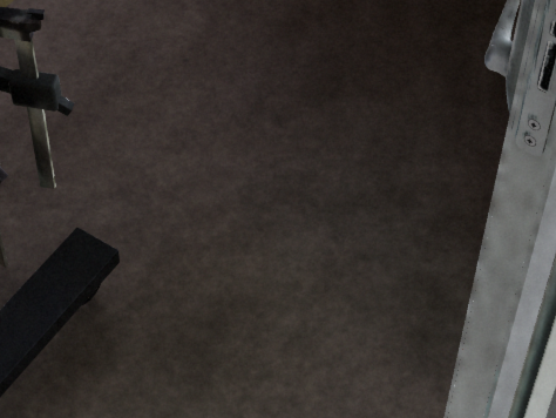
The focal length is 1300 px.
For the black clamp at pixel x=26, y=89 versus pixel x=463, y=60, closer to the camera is the black clamp at pixel x=26, y=89.
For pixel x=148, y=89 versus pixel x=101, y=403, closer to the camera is pixel x=101, y=403.
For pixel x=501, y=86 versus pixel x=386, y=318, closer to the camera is pixel x=386, y=318.
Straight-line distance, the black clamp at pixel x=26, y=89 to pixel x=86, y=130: 3 feet.
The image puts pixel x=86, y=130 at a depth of 7 feet.
